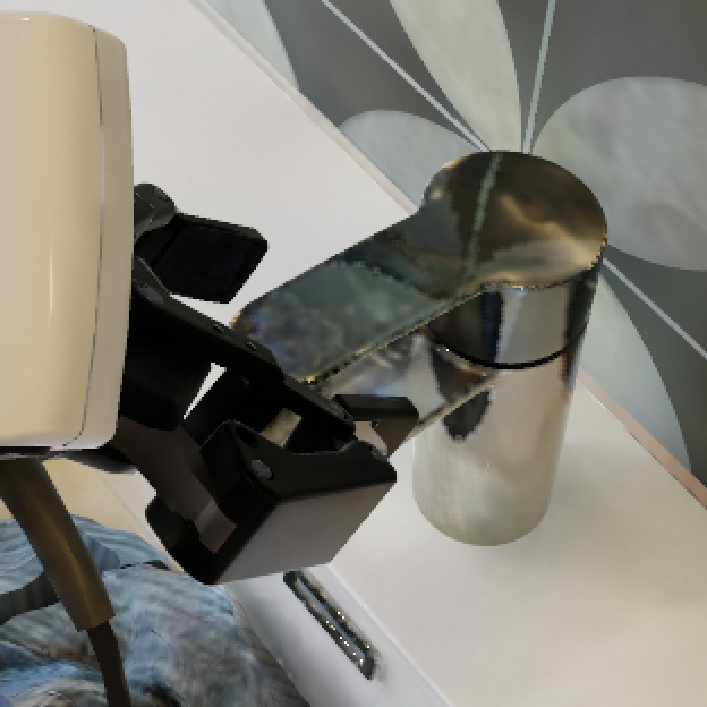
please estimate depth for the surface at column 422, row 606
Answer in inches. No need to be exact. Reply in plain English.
It's roughly 22 inches from the lens.
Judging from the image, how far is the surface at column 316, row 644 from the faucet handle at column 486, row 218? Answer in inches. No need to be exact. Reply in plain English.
About 8 inches.
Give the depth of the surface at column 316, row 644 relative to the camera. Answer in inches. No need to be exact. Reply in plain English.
24 inches from the camera.
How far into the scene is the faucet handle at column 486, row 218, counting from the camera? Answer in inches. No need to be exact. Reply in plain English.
I'd say 18 inches.
